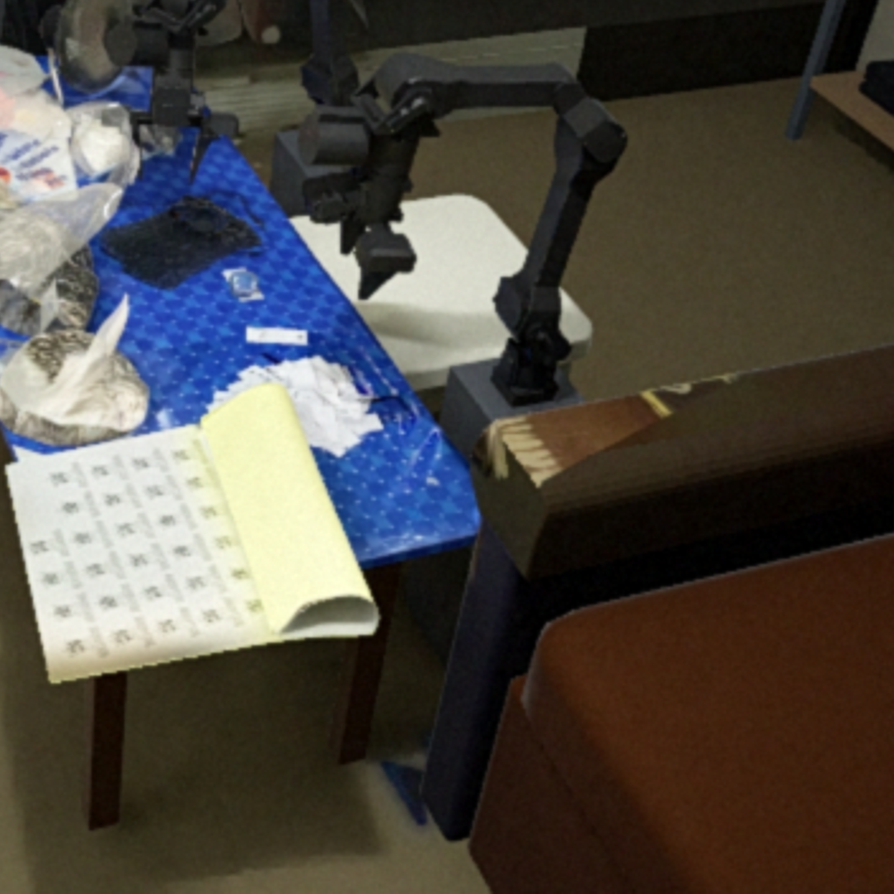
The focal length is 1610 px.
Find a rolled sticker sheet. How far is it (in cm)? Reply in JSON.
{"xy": [166, 509], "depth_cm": 184.0}
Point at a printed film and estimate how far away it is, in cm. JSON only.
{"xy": [13, 115], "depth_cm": 245.9}
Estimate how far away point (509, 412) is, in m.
2.034
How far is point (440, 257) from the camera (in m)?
2.354
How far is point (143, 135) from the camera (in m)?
2.467
